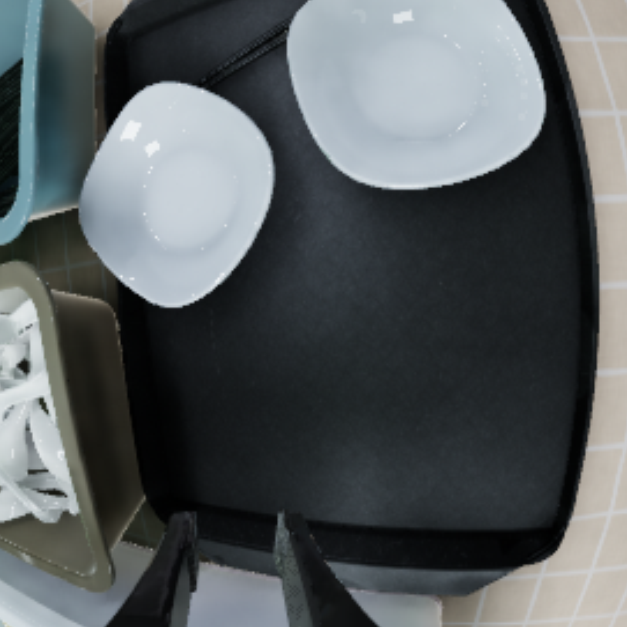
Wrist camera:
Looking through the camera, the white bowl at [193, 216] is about 25.2 cm away.
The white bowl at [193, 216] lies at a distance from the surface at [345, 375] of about 13.4 cm.
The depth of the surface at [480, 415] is 22.5 cm.
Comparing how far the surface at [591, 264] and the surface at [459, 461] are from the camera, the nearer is the surface at [591, 264].
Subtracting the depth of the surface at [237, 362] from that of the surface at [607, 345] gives -5.6 cm.
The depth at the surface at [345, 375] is 24.3 cm.
